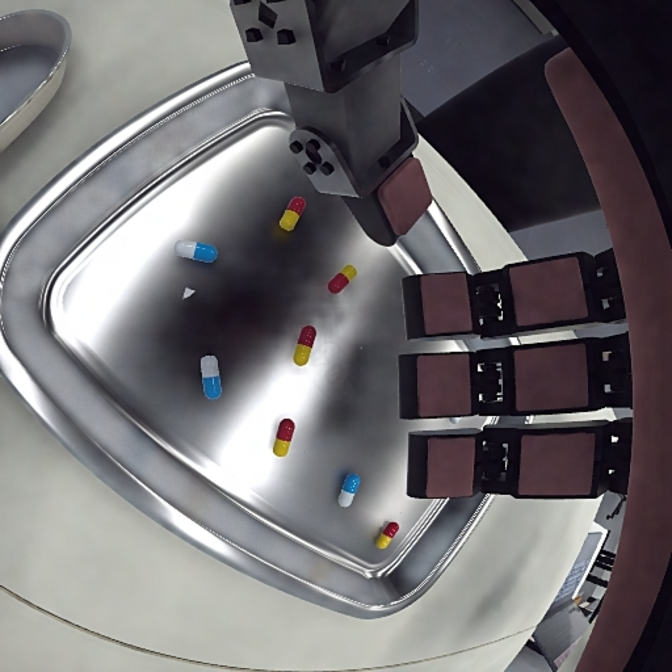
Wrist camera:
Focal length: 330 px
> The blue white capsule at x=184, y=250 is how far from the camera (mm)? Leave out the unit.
125
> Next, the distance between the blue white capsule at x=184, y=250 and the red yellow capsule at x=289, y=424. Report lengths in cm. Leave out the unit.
9.0
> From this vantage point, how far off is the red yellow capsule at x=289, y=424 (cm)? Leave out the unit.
14.6
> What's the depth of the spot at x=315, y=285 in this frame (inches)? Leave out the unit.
6.4
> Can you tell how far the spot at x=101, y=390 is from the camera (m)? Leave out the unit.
0.114
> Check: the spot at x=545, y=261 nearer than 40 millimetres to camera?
No.
